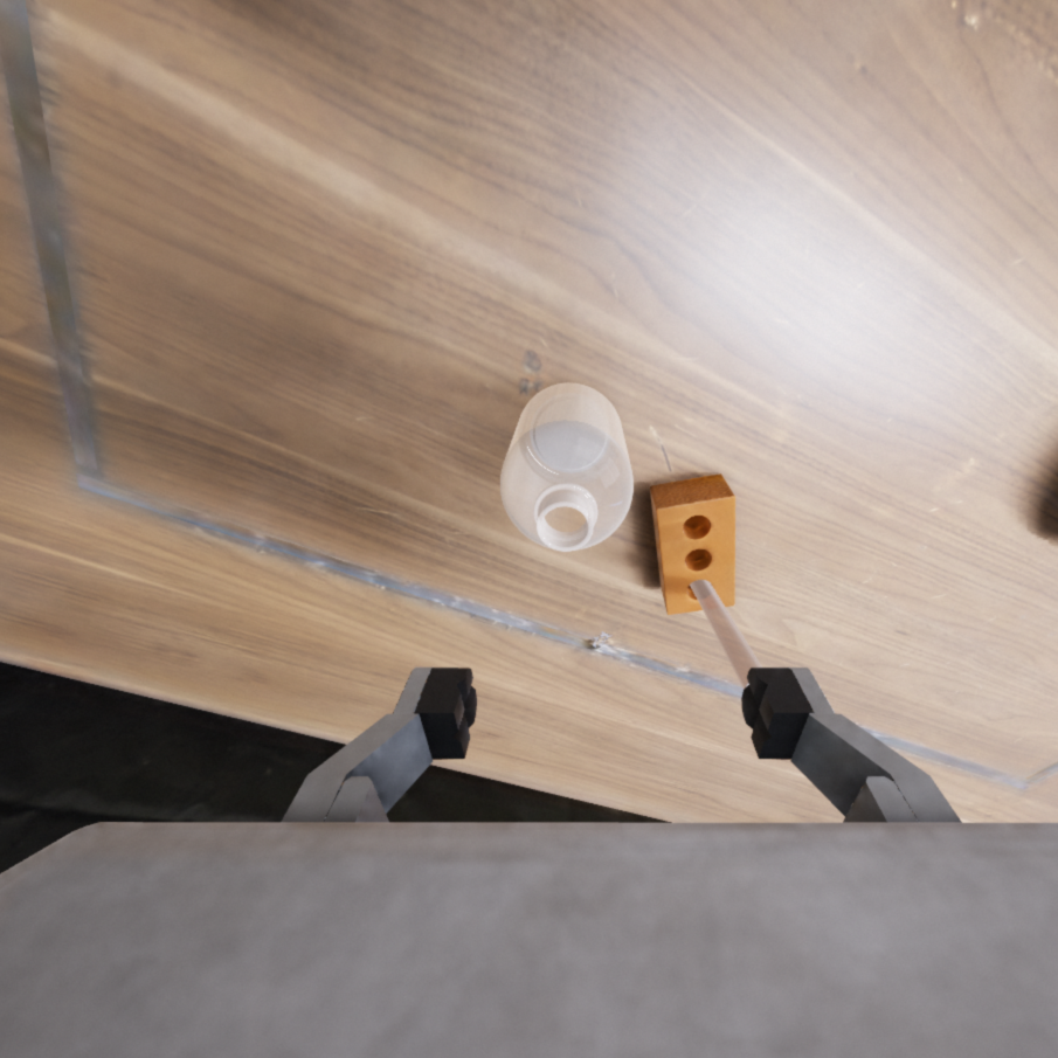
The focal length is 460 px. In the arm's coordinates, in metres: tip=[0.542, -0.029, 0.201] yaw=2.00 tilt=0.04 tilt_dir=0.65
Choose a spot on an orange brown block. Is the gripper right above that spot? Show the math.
Orange brown block: pixel (691, 526)
Going straight down, the gripper lands at: (597, 493)
Offset right in the picture ≈ 0.075 m
Offset up in the picture ≈ -0.072 m
Picture right, in the arm's axes = (cos(yaw), sin(yaw)) = (cos(2.00), sin(2.00)) = (-0.416, 0.909)
Picture up, in the arm's axes = (-sin(yaw), cos(yaw)) = (-0.909, -0.416)
Move = offset right × picture right + offset up × picture up = 0.075 × (-0.416, 0.909) + (-0.072) × (-0.909, -0.416) = (0.034, 0.098) m
Target = tip + move = (0.542, -0.029) + (0.034, 0.098) = (0.576, 0.069) m
Length of the move = √(0.034² + 0.098²) = 0.104 m
Lined up (within 0.02 m)? 0.104 ≥ 0.02, so no
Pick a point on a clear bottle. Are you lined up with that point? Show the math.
Clear bottle: pixel (561, 495)
Going straight down, the gripper lands at: (597, 493)
Offset right in the picture ≈ -0.017 m
Offset up in the picture ≈ 0.004 m
Picture right, in the arm's axes = (cos(yaw), sin(yaw)) = (cos(2.00), sin(2.00)) = (-0.416, 0.909)
Picture up, in the arm's axes = (-sin(yaw), cos(yaw)) = (-0.909, -0.416)
Move = offset right × picture right + offset up × picture up = -0.017 × (-0.416, 0.909) + 0.004 × (-0.909, -0.416) = (0.003, -0.017) m
Target = tip + move = (0.542, -0.029) + (0.003, -0.017) = (0.545, -0.046) m
Length of the move = √(0.003² + (-0.017)²) = 0.017 m
Lined up (within 0.02 m)? 0.017 < 0.02, so yes
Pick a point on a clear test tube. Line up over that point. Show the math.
Clear test tube: pixel (739, 661)
Going straight down, the gripper lands at: (597, 493)
Offset right in the picture ≈ 0.085 m
Offset up in the picture ≈ -0.098 m
Picture right, in the arm's axes = (cos(yaw), sin(yaw)) = (cos(2.00), sin(2.00)) = (-0.416, 0.909)
Picture up, in the arm's axes = (-sin(yaw), cos(yaw)) = (-0.909, -0.416)
Move = offset right × picture right + offset up × picture up = 0.085 × (-0.416, 0.909) + (-0.098) × (-0.909, -0.416) = (0.054, 0.118) m
Target = tip + move = (0.542, -0.029) + (0.054, 0.118) = (0.596, 0.089) m
Length of the move = √(0.054² + 0.118²) = 0.130 m
Lined up already (within 0.02 m)? 0.130 ≥ 0.02, so no
